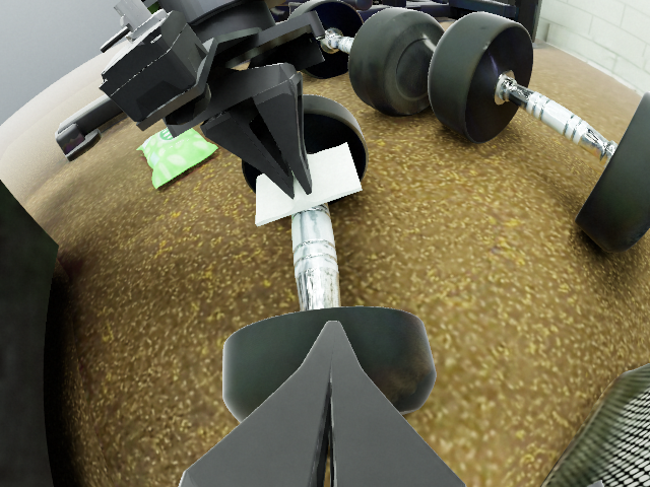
Question: Need depth of the green wet wipe packet at (x=177, y=151) from the camera.
1) 343 mm
2) 586 mm
Answer: 1

Question: Which one is more distant from the lens: point (x=205, y=367) or point (x=387, y=39)?
1) point (x=205, y=367)
2) point (x=387, y=39)
Answer: 2

Question: What is the depth value of the large black dumbbell at (x=492, y=53)?
1) 108 mm
2) 484 mm
3) 228 mm
4) 51 mm
Answer: 3

Question: Identify whichever of point (x=554, y=291) and point (x=277, y=29) lies farther from the camera.
1) point (x=277, y=29)
2) point (x=554, y=291)
Answer: 2

Question: How much distance lies between the green wet wipe packet at (x=177, y=151) and the large black dumbbell at (x=492, y=53), point to point?
1) 267 mm
2) 556 mm
3) 386 mm
4) 185 mm
Answer: 3

Question: Depth estimate for point (x=375, y=75), please.
1) 147 mm
2) 625 mm
3) 304 mm
4) 72 mm
Answer: 3

Question: Point (x=277, y=29) and point (x=568, y=332): distance?
1) 293 mm
2) 141 mm
3) 203 mm
4) 98 mm
Answer: 1

